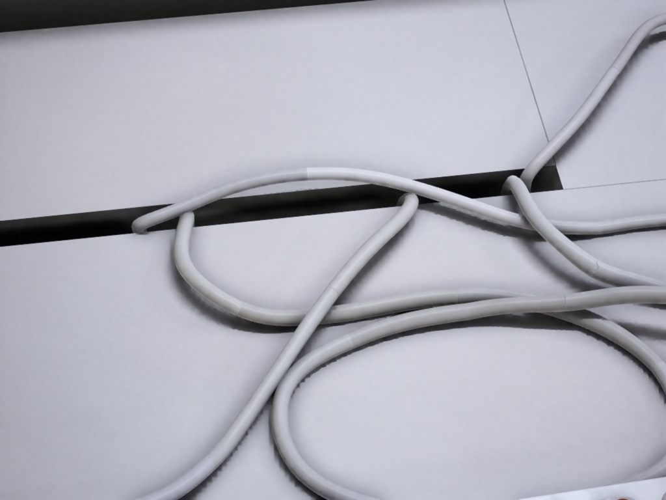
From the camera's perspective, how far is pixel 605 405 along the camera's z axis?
84.1 centimetres

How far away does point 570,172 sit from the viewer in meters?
0.943

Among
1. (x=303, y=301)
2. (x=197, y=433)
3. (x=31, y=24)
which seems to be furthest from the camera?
(x=31, y=24)

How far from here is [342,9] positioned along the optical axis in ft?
3.361

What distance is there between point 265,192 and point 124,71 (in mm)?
135

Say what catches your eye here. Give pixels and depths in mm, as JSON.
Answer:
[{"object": "thick power cord", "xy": [447, 312], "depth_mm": 863}]

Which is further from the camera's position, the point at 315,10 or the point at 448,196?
the point at 315,10

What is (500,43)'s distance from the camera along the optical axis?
3.310 ft

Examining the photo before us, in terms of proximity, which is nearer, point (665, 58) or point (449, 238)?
point (449, 238)

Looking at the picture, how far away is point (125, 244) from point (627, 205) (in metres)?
0.300

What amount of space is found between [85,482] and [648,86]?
441 mm

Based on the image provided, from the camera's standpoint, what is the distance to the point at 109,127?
37.59 inches

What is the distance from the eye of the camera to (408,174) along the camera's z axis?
938mm

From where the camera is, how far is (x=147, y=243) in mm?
900

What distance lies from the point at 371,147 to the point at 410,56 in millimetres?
83

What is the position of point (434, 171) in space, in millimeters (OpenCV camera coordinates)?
(62, -48, 940)

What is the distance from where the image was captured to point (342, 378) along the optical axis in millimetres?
847

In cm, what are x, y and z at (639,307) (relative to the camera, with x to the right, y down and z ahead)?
(17.5, 3.3, 88.2)
